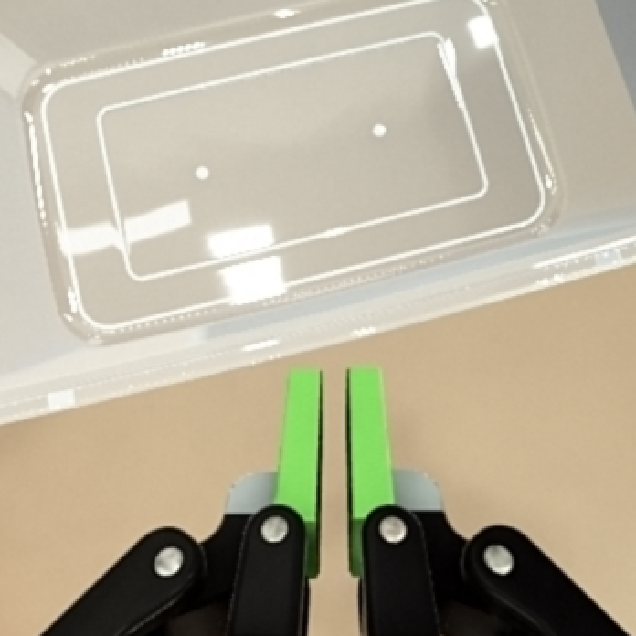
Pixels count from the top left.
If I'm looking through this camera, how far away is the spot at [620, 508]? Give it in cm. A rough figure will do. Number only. 27
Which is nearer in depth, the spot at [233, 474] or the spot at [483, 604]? spot at [483, 604]
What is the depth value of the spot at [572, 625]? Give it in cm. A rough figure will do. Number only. 9
